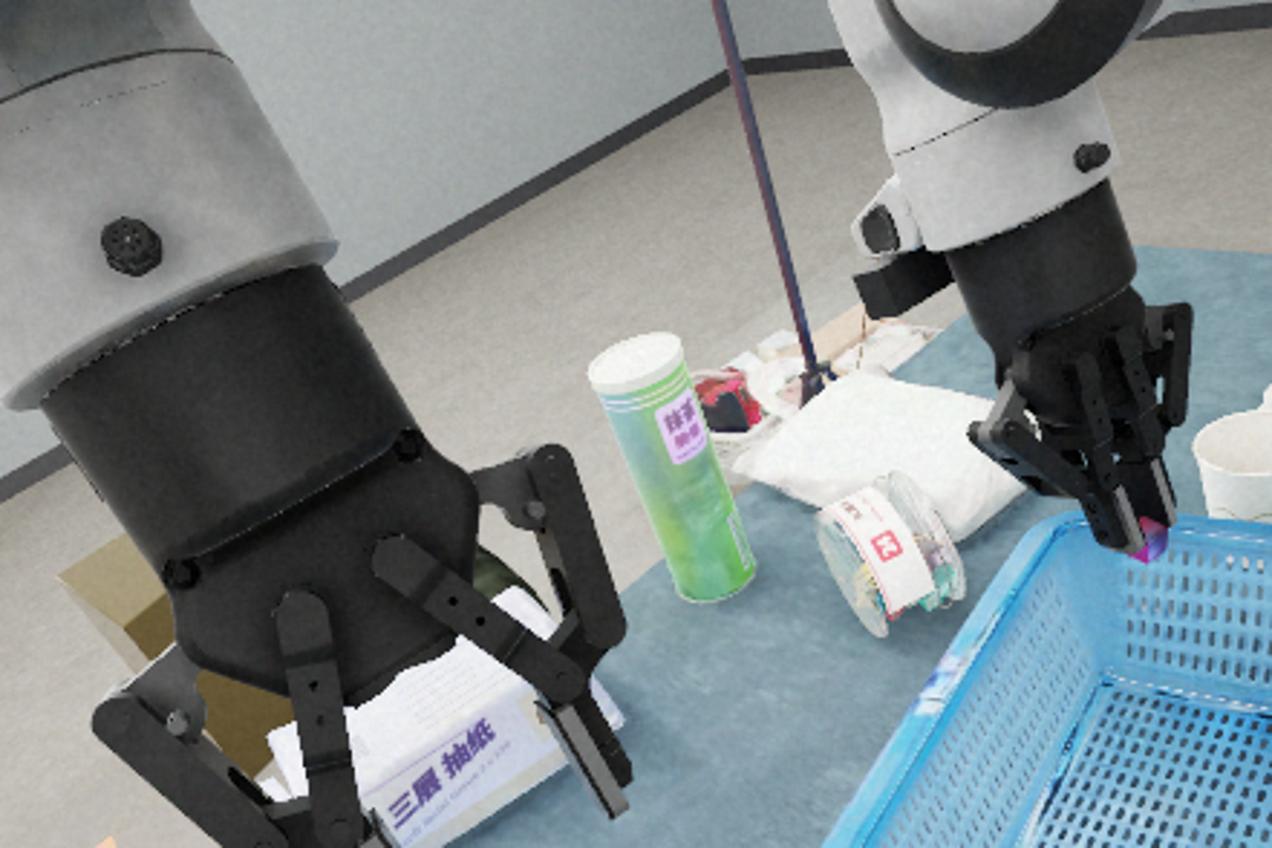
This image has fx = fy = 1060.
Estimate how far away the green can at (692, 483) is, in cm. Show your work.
Actual span ≈ 6.4 cm
Opposite edges: (643, 503), (723, 472)
Span in the image = sqrt((723 - 643)^2 + (503 - 472)^2) = 86 px
Distance = focal length * actual span / span in the image = 1060 * 6.4 / 86 = 78.9 cm
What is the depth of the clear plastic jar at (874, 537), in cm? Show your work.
Actual span ≈ 8.3 cm
Opposite edges: (849, 496), (914, 604)
Span in the image = sqrt((914 - 849)^2 + (604 - 496)^2) = 126 px
Distance = focal length * actual span / span in the image = 1060 * 8.3 / 126 = 69.8 cm
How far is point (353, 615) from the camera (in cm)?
27.1
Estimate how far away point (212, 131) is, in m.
0.229
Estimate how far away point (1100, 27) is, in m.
0.312
